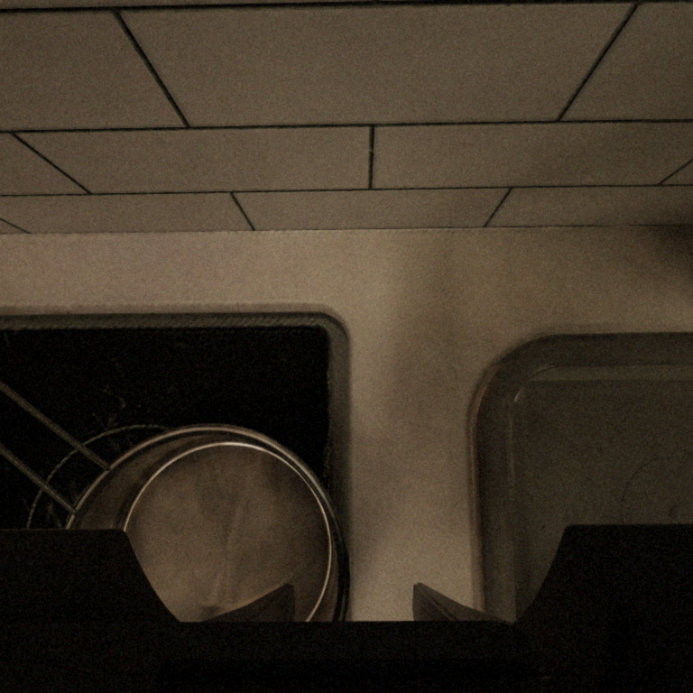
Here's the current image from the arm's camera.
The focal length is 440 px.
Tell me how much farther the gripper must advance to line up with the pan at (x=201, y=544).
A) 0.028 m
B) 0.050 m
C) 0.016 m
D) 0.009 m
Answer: A) 0.028 m
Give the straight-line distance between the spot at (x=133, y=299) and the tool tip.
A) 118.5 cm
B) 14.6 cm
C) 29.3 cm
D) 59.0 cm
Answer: B) 14.6 cm
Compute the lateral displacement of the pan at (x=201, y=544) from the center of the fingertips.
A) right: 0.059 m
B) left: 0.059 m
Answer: B) left: 0.059 m
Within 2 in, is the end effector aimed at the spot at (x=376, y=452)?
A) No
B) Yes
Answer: B) Yes
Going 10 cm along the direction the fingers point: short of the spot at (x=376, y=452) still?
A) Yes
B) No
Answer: B) No
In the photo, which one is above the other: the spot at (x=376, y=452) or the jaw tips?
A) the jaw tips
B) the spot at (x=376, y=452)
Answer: B) the spot at (x=376, y=452)
